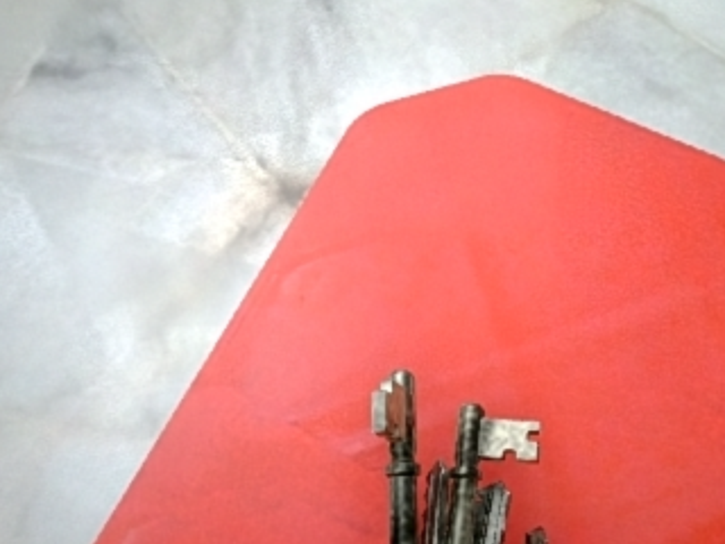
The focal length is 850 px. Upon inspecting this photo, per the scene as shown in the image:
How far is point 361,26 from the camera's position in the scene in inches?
32.72

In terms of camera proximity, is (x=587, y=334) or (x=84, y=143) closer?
(x=587, y=334)

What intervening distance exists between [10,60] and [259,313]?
2.269 feet

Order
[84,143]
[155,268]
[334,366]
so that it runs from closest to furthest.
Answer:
1. [334,366]
2. [155,268]
3. [84,143]

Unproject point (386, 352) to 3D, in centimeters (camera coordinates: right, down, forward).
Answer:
(0.6, 2.1, 22.7)

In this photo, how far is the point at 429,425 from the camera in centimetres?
21.9

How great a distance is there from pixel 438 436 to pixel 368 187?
0.07m

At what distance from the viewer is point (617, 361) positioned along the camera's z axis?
224mm

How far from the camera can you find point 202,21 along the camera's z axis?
2.744 feet

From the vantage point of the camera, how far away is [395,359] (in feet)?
0.74

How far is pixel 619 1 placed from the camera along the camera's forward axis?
0.84 meters

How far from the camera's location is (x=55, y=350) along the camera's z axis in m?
0.70

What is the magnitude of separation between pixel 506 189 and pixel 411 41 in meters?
0.61

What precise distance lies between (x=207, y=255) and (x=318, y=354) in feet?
1.71

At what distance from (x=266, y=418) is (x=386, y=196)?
7.2cm

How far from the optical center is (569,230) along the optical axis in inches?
9.47

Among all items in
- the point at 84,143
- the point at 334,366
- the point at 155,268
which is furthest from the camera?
the point at 84,143

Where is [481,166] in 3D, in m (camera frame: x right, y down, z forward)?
(0.035, -0.031, 0.250)

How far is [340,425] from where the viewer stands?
0.22m

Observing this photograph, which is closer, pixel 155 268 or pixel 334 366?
pixel 334 366

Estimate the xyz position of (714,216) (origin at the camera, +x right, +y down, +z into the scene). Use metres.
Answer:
(0.103, -0.016, 0.241)

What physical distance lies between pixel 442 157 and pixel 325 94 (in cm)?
56.6
